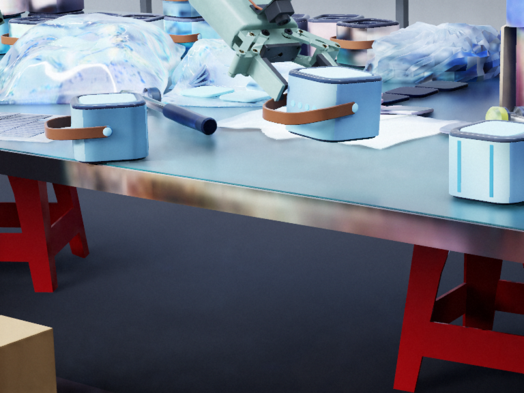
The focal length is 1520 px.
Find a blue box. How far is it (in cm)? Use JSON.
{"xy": [357, 113], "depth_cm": 165.0}
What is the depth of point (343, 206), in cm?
155.9
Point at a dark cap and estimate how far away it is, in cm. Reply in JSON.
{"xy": [409, 92], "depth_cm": 218.8}
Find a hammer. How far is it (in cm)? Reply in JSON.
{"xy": [180, 112], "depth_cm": 198.8}
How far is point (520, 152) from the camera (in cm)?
150.6
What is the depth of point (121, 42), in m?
2.261
